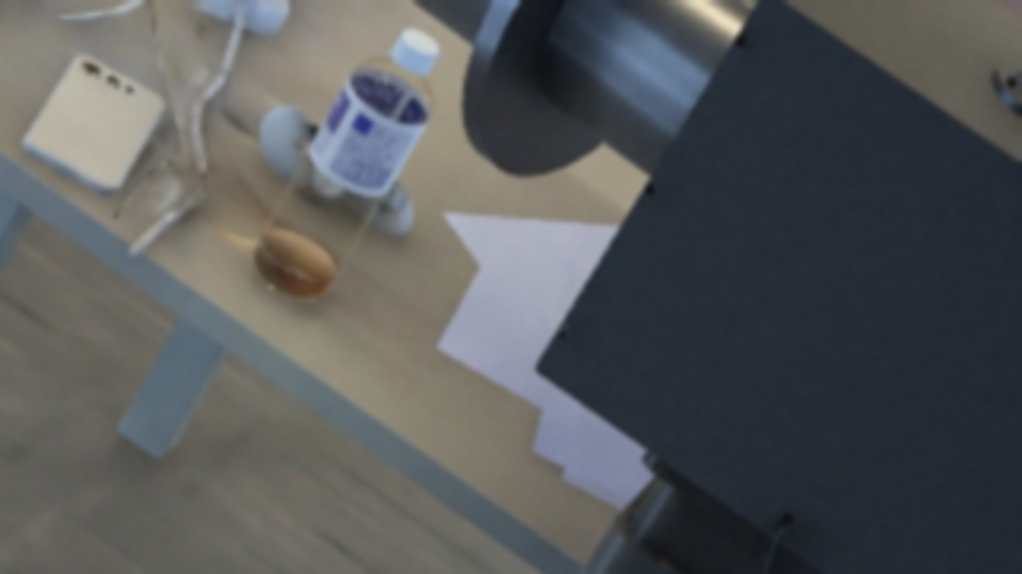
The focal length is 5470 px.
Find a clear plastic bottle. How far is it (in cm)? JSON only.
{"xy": [366, 109], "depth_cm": 380.8}
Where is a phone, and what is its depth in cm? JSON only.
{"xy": [106, 122], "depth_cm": 395.8}
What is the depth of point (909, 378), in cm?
313.5
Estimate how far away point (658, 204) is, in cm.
316.3
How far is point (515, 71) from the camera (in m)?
3.200
